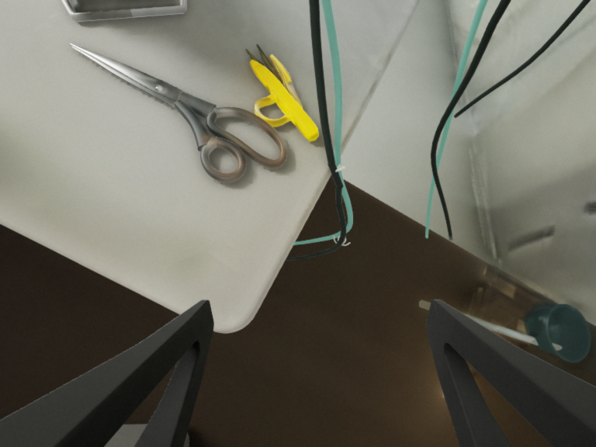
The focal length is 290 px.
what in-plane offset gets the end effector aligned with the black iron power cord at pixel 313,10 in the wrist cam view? Shift it 3 mm left and 124 mm up.
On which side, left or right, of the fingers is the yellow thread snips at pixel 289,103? For the yellow thread snips, it's left.
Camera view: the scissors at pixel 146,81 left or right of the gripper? That's left.
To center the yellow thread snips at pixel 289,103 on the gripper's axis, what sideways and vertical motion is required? Aligning the claw with the yellow thread snips at pixel 289,103 in the gripper frame takes 27 mm left and 51 mm up.
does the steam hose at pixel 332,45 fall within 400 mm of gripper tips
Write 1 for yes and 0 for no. 1
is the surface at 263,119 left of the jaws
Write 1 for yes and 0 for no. 1
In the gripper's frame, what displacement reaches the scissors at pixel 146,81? The gripper should go 165 mm left, 73 mm up and 227 mm forward.
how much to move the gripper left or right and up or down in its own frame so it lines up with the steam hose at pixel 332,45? The sideways and vertical offset from the gripper's axis to the steam hose at pixel 332,45 is 14 mm right and 102 mm up.
